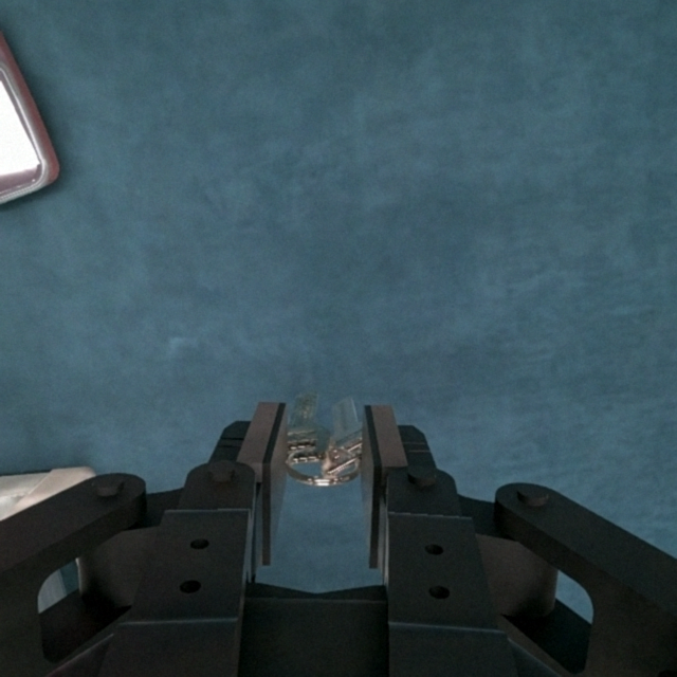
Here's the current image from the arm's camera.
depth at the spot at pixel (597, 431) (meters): 0.262
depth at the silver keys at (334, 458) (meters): 0.167
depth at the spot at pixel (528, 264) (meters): 0.243
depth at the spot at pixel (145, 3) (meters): 0.220
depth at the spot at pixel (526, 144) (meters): 0.230
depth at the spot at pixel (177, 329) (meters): 0.254
